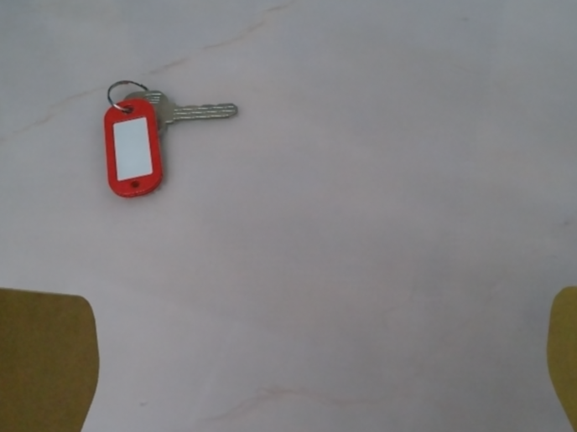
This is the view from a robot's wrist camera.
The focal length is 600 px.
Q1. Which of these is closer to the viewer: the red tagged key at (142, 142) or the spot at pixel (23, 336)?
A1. The spot at pixel (23, 336)

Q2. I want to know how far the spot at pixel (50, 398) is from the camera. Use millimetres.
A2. 79 millimetres

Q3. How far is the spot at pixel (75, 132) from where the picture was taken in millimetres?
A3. 264 millimetres

